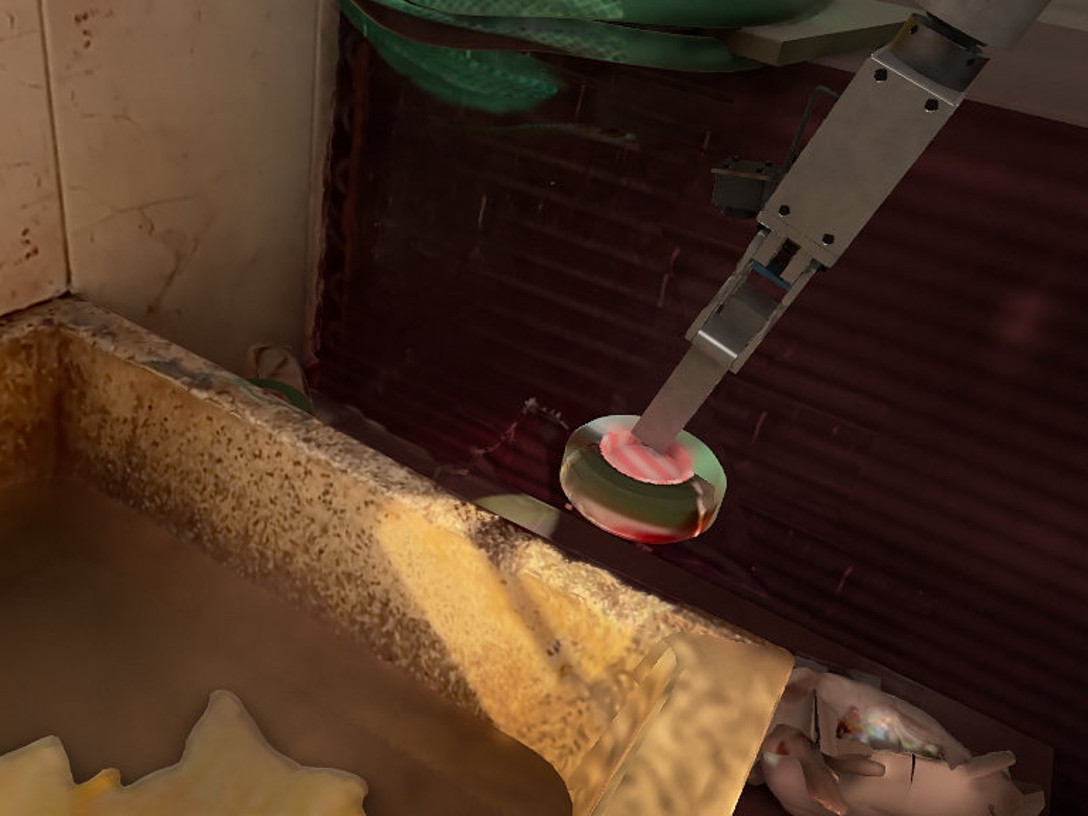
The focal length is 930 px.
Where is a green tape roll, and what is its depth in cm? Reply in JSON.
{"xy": [624, 485], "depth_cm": 48.8}
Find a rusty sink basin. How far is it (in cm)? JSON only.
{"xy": [595, 663], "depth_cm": 47.1}
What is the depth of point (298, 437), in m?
0.540
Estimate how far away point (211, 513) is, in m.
0.583
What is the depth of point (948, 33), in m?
0.383
